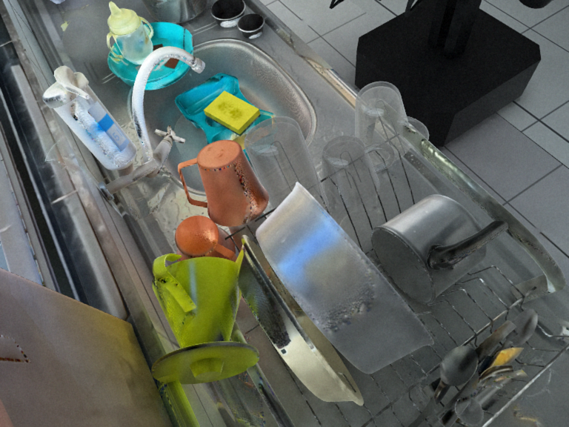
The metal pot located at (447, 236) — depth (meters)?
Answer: Close to 0.530 m.
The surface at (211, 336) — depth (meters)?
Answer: Close to 0.410 m.
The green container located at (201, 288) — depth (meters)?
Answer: Close to 0.421 m.
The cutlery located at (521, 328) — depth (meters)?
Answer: Close to 0.527 m.
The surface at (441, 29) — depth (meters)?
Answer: Close to 1.724 m.
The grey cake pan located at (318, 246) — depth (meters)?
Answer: Close to 0.377 m.
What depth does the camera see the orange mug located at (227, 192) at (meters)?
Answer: Looks like 0.498 m.
